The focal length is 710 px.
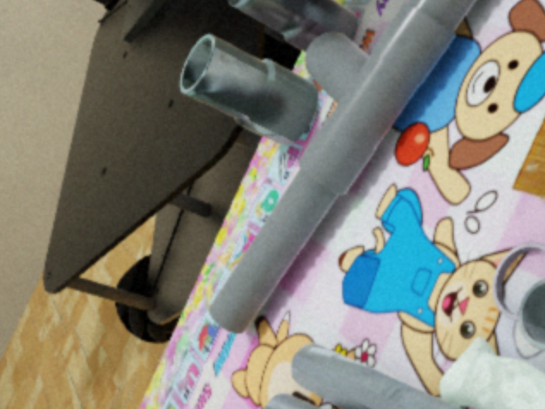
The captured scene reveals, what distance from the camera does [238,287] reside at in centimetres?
48.5

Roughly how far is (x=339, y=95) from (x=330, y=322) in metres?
0.144

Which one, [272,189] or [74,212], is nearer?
[272,189]

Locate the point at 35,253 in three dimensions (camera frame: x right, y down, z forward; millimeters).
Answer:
(-733, 151, 2201)

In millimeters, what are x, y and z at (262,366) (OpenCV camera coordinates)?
(-7, 111, 487)

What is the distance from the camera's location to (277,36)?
1.051 meters

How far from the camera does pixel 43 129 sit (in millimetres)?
2071

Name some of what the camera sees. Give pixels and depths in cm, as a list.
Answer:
- large gray coupling [293, 19]: 51.2 cm

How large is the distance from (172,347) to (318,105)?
0.783 ft

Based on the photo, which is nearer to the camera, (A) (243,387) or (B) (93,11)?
(A) (243,387)

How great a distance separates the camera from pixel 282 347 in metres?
0.475

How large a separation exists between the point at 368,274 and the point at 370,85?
11.4 cm

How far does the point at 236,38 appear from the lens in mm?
765

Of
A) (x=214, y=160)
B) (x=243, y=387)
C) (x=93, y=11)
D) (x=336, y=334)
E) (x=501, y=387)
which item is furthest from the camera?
(x=93, y=11)

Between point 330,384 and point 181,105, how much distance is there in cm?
51.7

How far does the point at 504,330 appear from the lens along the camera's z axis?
335 millimetres

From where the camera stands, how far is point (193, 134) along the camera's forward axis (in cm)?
77.3

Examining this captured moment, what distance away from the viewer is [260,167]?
0.585 metres
